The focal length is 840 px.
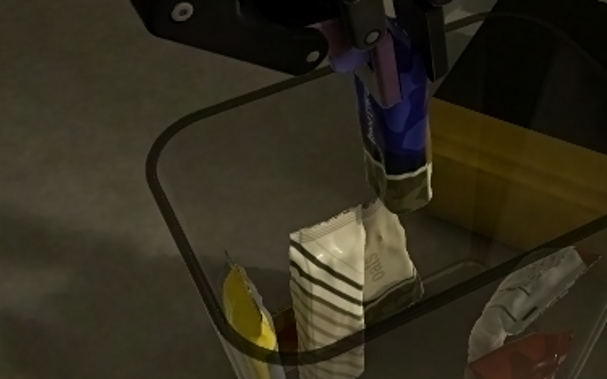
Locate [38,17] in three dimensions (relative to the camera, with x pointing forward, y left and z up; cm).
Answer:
(58.1, 17.9, 11.7)

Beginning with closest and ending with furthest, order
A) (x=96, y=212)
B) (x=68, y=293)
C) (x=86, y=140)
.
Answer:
(x=68, y=293) < (x=96, y=212) < (x=86, y=140)

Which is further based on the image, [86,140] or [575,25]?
[86,140]

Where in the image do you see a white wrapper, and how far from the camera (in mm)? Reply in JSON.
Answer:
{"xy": [318, 321], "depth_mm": 341}

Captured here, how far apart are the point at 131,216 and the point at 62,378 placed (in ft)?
0.316

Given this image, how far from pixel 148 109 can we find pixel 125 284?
0.127 meters

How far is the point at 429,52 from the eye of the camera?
0.258m

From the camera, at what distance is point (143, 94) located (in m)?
0.522

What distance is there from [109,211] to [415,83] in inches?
9.43

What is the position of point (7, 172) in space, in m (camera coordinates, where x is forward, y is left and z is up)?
(0.486, 0.165, 0.010)

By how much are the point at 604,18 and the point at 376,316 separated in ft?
0.743

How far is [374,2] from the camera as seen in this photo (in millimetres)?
220

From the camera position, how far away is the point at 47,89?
1.741ft

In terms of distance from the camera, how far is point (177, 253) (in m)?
0.440

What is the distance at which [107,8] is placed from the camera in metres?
0.583

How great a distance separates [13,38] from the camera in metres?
0.567

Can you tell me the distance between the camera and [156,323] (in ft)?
1.355

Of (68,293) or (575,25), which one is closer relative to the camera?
(68,293)
